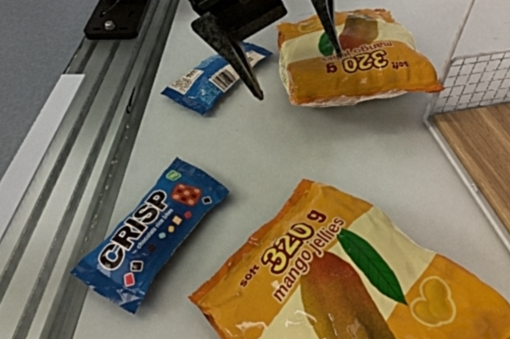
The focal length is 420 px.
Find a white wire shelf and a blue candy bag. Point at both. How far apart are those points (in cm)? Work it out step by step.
White wire shelf: pixel (451, 155), depth ≈ 39.7 cm
Blue candy bag: pixel (133, 251), depth ≈ 32.6 cm
Difference in the image plane ≈ 28.7 cm
Depth difference = 39.7 - 32.6 = 7.1 cm
Straight-line distance = sqrt(difference in the image plane^2 + depth difference^2) = sqrt(28.7^2 + 7.1^2) = 29.6 cm
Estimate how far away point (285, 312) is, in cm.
25.6
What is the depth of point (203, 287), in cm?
29.4
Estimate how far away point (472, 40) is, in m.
0.53
